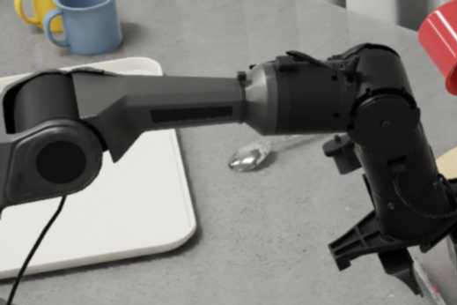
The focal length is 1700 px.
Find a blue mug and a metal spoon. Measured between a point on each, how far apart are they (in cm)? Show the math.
Blue mug: pixel (89, 24), depth ≈ 193.0 cm
Metal spoon: pixel (246, 155), depth ≈ 174.1 cm
Offset across the image ≈ 24.7 cm
Depth offset = 193.0 - 174.1 = 18.9 cm
Distance = √(offset across the image² + depth offset²) = √(24.7² + 18.9²) = 31.1 cm
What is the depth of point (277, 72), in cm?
130.6
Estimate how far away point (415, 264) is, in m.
1.58
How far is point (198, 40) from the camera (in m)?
1.97
